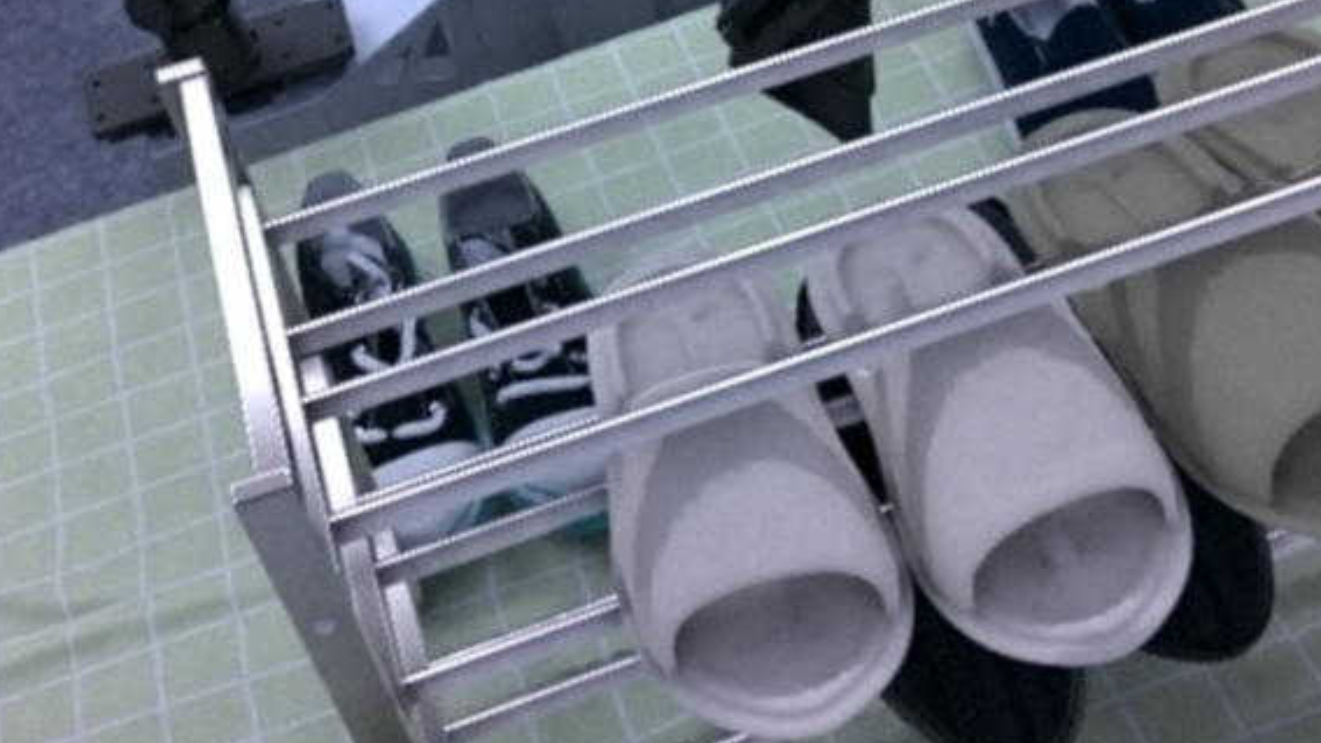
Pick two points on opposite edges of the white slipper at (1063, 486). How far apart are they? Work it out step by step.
Physical size ≈ 10.8 cm
Opposite edges: (902, 542), (1164, 451)
Size in pixels = sqrt((1164 - 902)^2 + (542 - 451)^2) = 277 px
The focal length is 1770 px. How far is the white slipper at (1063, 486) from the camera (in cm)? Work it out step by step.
Depth = focal length * physical size / size in pixels = 1770 * 10.8 / 277 = 69.0 cm
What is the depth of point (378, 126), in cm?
125.7
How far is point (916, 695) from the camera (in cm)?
78.6
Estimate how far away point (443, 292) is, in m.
0.697
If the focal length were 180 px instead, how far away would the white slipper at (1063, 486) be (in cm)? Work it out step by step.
Depth = focal length * physical size / size in pixels = 180 * 10.8 / 277 = 7.0 cm
